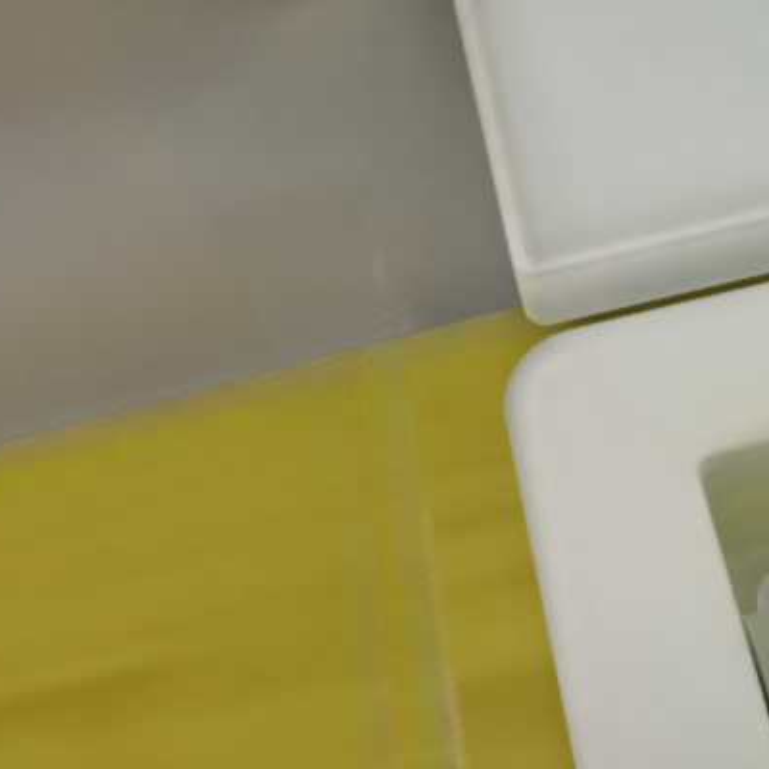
Prompt: How far is the fingertip position from the point at 671,156? Roughly is fine. Tell me briefly.
Response: Around 9 centimeters, I'd say.

Prompt: How far away from the viewer does the point at 575,368 sit? Roughly is fine. Answer in a sentence.
Response: It's 16 centimeters away.

Prompt: lateral/vertical alignment correction for the point at 575,368
Roughly is fine. Tell me briefly.
Response: 0 centimeters to the right and 1 centimeter up.

Prompt: Distance from the jaw tips to the point at 664,575 along the approach axis? Roughly is fine. Tell me briefly.
Response: The point at 664,575: 3 centimeters.

Prompt: Looking at the image, how far left or right of the fingertips is the point at 664,575? Roughly is fine. Tell me briefly.
Response: Around 1 centimeter to the right.

